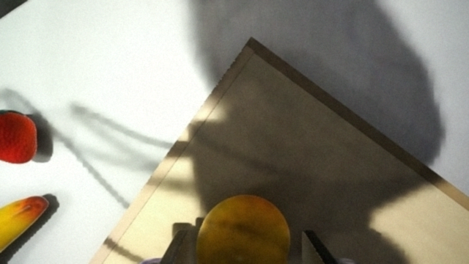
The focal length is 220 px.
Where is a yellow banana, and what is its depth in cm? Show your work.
Pixel: (13, 222)
Opposite edges: (5, 206), (26, 229)
Span in the image = √((26 - 5)² + (229 - 206)²) = 31 px
Real span ≈ 2.8 cm
Distance from the camera = focal length · real span / span in the image = 220 · 2.8 / 31 = 19.9 cm
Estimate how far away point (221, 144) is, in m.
0.166
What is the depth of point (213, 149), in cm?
16.6
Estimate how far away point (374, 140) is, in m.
0.166
